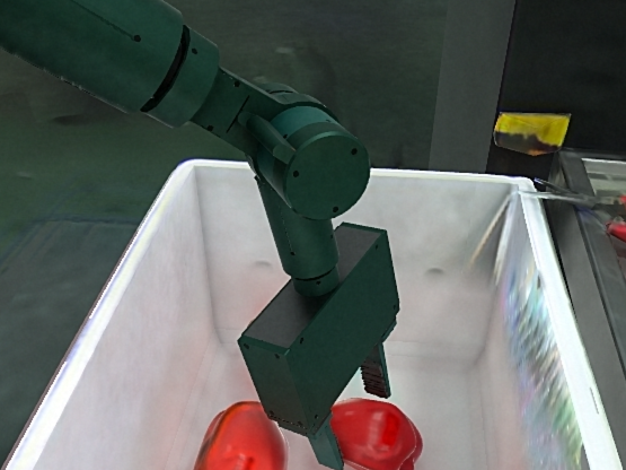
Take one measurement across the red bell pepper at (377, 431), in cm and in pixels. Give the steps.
Physical size: about 6.6 cm
Opposite edges: (351, 467), (396, 406)
Size in pixels = sqrt((396 - 351)^2 + (467 - 406)^2) = 76 px
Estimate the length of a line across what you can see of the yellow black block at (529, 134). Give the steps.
Physical size: about 7.2 cm
Opposite edges: (492, 134), (566, 134)
Size in pixels = 566 - 492 = 74 px
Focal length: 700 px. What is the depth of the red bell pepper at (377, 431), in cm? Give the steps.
Depth = focal length * physical size / size in pixels = 700 * 6.6 / 76 = 60.8 cm
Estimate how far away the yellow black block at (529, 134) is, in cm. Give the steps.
Depth = focal length * physical size / size in pixels = 700 * 7.2 / 74 = 68.1 cm
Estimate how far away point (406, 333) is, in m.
0.768
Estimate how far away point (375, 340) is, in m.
0.593
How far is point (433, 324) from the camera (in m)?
0.758
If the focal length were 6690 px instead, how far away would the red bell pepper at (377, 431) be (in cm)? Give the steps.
Depth = focal length * physical size / size in pixels = 6690 * 6.6 / 76 = 581.0 cm
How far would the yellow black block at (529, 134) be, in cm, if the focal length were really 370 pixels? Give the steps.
Depth = focal length * physical size / size in pixels = 370 * 7.2 / 74 = 36.0 cm
